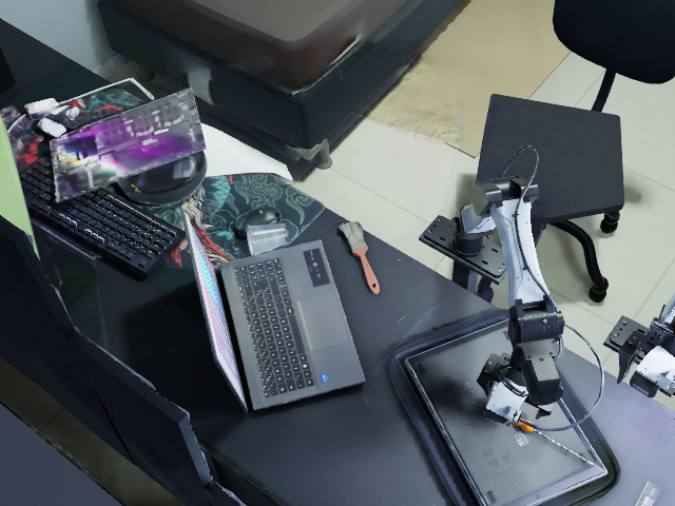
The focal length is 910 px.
Between the open grey laptop @ [291, 299] and the white paper sheet @ [218, 153], the greater distance from the camera belongs to the white paper sheet.
The depth of the point at [336, 254] is 202 cm.
Out of the purple grey rectangular panel @ [114, 156] and the point at [317, 448], the one further from the camera is the purple grey rectangular panel @ [114, 156].
The actual distance between the white paper sheet @ [218, 153] and the point at [368, 66] is close to 102 cm.
In camera coordinates, the point at [554, 139] has a depth of 264 cm.
In camera coordinates, the point at [368, 66] has a depth of 307 cm.
distance from the purple grey rectangular panel @ [114, 156] to the open grey laptop @ [291, 299] is roughly 57 cm
